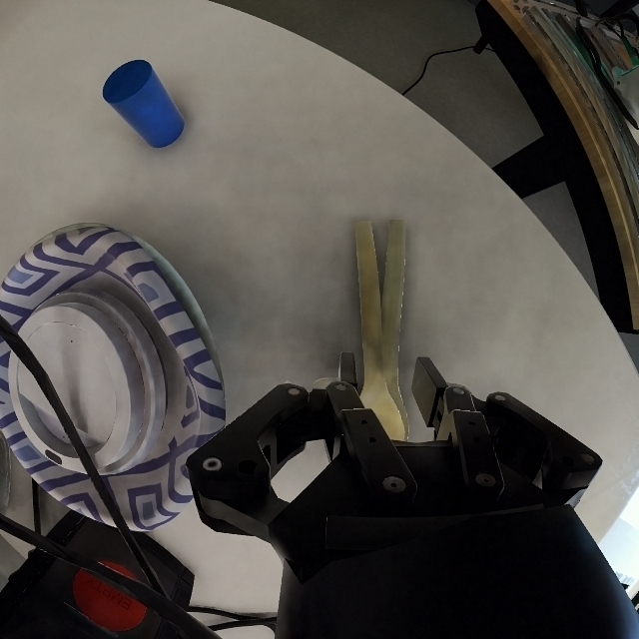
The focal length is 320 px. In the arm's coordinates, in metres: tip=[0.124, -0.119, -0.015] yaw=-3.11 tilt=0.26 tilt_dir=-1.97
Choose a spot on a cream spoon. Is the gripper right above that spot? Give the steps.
Cream spoon: pixel (394, 306)
Spot straight below the gripper: (381, 369)
Offset right in the picture ≈ 0.006 m
Offset up in the picture ≈ 0.037 m
Picture right, in the arm's axes = (cos(yaw), sin(yaw)) = (cos(-3.11), sin(-3.11)) = (-1.000, -0.032)
Picture up, in the arm's axes = (-sin(yaw), cos(yaw)) = (0.032, -1.000)
Move = offset right × picture right + offset up × picture up = 0.006 × (-1.000, -0.032) + 0.037 × (0.032, -1.000) = (-0.005, -0.037) m
Target = tip + move = (0.124, -0.119) + (-0.005, -0.037) = (0.119, -0.156) m
Length of the move = √((-0.005)² + (-0.037)²) = 0.037 m
Lined up (within 0.02 m)? 0.037 ≥ 0.02, so no
